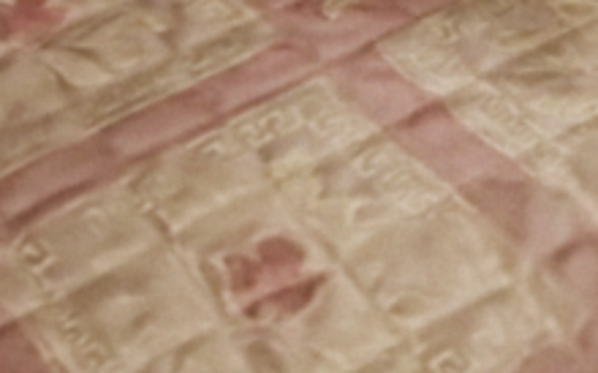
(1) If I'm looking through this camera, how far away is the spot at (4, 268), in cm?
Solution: Approximately 40.4 cm
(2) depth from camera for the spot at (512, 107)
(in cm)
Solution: Approximately 42.0 cm
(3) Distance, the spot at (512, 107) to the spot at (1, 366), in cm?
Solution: Approximately 13.9 cm
